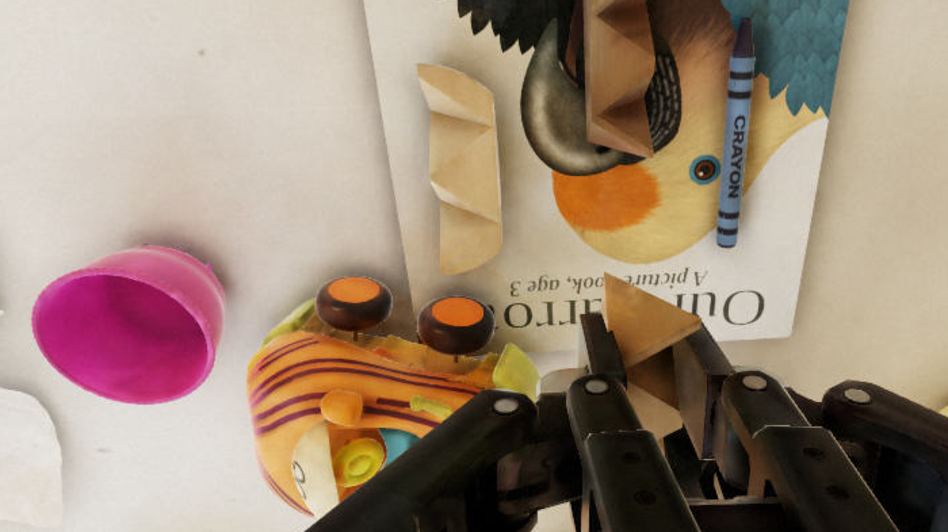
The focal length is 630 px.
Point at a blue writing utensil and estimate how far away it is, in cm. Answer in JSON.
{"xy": [730, 213], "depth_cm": 24.0}
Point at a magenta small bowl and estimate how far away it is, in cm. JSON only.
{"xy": [80, 324], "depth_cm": 24.2}
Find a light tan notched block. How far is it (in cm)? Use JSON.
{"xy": [453, 180], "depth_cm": 21.0}
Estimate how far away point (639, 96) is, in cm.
21.8
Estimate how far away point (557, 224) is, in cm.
24.7
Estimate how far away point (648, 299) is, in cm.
15.5
